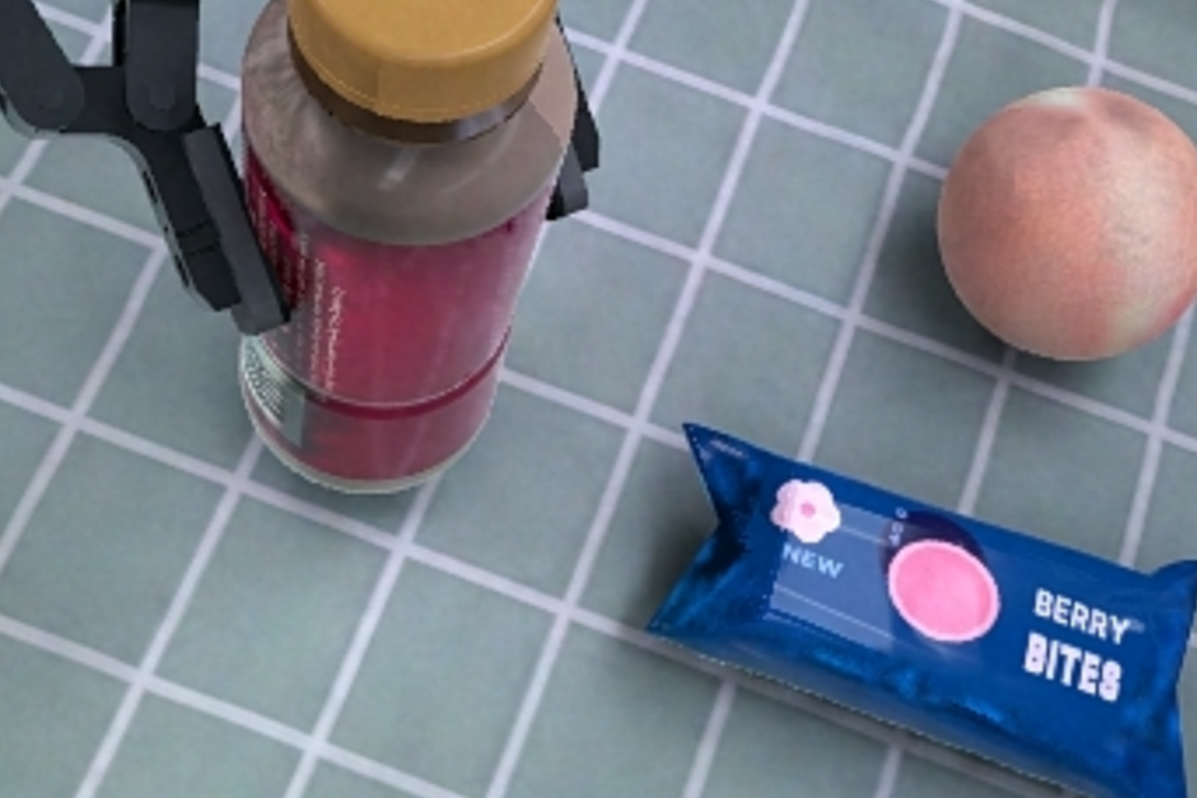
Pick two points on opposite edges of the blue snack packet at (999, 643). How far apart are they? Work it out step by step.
Physical span ≈ 10.3 cm
Endpoints: (693, 561), (1175, 691)
Apparent span = √((1175 − 693)² + (691 − 561)²) = 499 px
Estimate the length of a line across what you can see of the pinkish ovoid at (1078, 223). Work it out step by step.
Physical span ≈ 6.1 cm
Endpoints: (1078, 88), (1078, 360)
Apparent span = 360 − 88 = 272 px
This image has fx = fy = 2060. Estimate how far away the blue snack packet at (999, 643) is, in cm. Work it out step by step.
Distance from the camera = focal length × physical span / apparent span = 2060 × 10.3 / 499 = 42.5 cm
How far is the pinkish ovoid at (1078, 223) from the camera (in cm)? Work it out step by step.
Distance from the camera = focal length × physical span / apparent span = 2060 × 6.1 / 272 = 46.2 cm
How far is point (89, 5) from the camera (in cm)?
50.2
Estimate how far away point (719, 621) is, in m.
0.42
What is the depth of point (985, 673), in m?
0.42
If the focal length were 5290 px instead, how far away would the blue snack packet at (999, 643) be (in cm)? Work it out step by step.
Distance from the camera = focal length × physical span / apparent span = 5290 × 10.3 / 499 = 109.2 cm
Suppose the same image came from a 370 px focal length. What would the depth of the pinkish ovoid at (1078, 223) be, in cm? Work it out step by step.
Distance from the camera = focal length × physical span / apparent span = 370 × 6.1 / 272 = 8.3 cm
